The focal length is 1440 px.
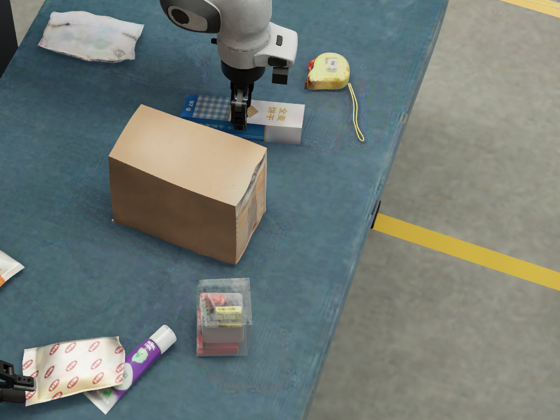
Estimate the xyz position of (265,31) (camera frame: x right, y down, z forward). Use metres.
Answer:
(-0.023, -0.286, 2.302)

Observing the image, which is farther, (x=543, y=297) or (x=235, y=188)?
(x=543, y=297)

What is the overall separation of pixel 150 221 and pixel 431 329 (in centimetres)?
101.3

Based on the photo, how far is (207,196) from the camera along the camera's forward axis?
225.6cm

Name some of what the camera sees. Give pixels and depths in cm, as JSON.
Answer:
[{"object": "cardboard box", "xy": [150, 182], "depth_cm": 229.6}, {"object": "yellow tape measure", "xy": [330, 74], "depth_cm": 256.9}, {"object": "clear plastic box", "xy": [217, 319], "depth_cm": 220.3}]

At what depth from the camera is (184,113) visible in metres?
2.495

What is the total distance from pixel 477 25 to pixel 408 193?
574 millimetres

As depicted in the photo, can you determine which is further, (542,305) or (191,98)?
(542,305)

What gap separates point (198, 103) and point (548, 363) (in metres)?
1.104

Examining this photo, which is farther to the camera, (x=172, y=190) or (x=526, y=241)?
(x=526, y=241)

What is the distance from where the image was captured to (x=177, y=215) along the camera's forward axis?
2.328 meters

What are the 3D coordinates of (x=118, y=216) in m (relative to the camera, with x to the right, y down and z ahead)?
(-0.270, 0.012, 2.404)

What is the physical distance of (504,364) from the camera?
3146 mm

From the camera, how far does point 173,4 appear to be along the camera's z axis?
7.412ft

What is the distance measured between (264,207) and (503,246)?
3.454ft

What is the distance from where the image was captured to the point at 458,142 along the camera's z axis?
3.489 m

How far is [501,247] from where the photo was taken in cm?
331.9

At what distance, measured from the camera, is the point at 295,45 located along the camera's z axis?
2.350 metres
